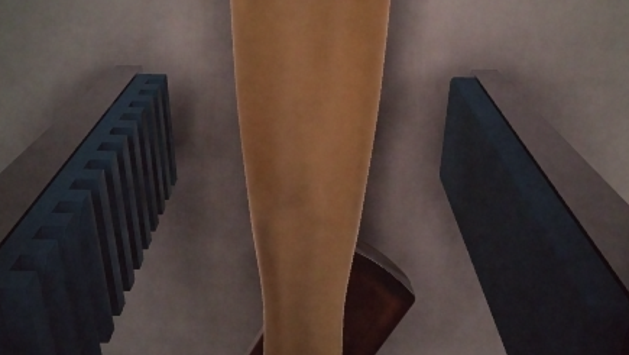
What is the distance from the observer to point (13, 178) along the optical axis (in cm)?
5.6

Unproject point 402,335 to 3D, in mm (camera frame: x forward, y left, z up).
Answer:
(101, -14, -26)

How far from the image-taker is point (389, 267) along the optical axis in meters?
0.10

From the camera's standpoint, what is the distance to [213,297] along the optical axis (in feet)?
0.33

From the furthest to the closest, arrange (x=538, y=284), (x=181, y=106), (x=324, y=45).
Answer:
(x=181, y=106) → (x=324, y=45) → (x=538, y=284)

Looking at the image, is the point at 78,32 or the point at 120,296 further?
the point at 78,32

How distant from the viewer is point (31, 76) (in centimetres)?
9.2

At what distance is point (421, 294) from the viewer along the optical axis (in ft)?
0.33

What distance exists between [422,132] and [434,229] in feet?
0.05

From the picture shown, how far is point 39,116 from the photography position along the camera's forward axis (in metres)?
0.09

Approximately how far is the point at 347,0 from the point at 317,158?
1.9 centimetres

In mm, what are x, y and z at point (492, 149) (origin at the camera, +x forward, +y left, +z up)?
(65, -19, 3)

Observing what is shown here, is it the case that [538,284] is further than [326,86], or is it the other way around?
[326,86]

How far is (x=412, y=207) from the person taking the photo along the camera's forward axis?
97 mm

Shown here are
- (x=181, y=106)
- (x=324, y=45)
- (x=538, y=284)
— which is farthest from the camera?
(x=181, y=106)

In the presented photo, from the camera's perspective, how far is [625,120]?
93mm

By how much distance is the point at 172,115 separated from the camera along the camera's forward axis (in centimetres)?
9.4

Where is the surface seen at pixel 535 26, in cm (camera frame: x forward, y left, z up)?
(9.1, -3.2, 2.2)

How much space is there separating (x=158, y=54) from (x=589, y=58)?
0.06m

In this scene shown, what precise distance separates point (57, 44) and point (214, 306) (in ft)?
0.15

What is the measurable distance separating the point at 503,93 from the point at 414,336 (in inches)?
1.73

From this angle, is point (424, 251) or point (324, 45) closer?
point (324, 45)

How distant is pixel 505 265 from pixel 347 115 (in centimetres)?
2.6
